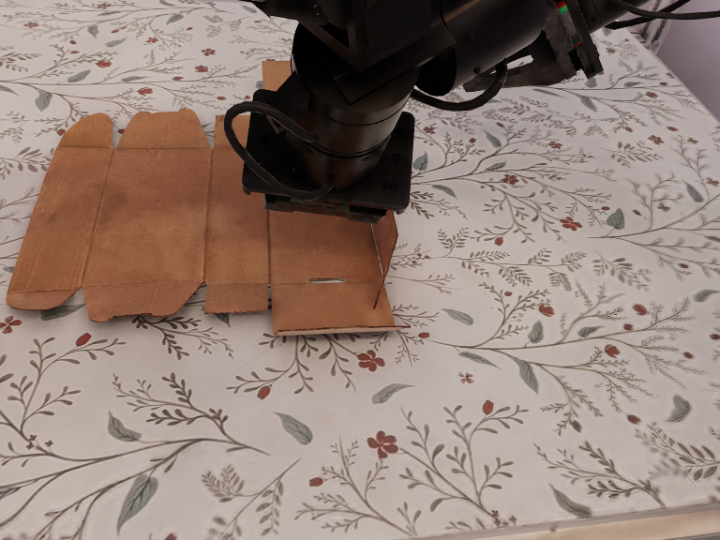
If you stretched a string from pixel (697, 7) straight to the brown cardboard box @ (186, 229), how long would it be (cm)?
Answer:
79.5
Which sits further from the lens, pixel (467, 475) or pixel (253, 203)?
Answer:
pixel (253, 203)
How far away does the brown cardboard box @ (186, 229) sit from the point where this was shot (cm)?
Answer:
47.3
